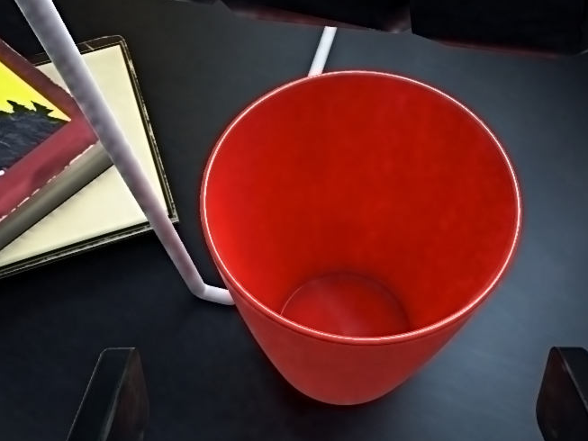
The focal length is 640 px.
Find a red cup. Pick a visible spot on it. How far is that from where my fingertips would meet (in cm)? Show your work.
Where the fingertips would meet: at (341, 334), depth ≈ 15.1 cm
Red cup: at (412, 238), depth ≈ 21.7 cm
Ahead = object depth - fingertip depth = 21.7 - 15.1 = 6.6 cm
Right of the fingertips ≈ 2.7 cm
Down from the fingertips ≈ -2.2 cm
Total distance = √(ahead² + right² + down²) = √(6.6² + 2.7² + (-2.2)²) = 7.5 cm
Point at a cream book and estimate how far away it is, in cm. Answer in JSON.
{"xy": [71, 230], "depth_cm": 24.5}
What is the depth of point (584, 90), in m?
0.30
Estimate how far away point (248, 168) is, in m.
0.18
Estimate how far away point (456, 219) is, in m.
0.19
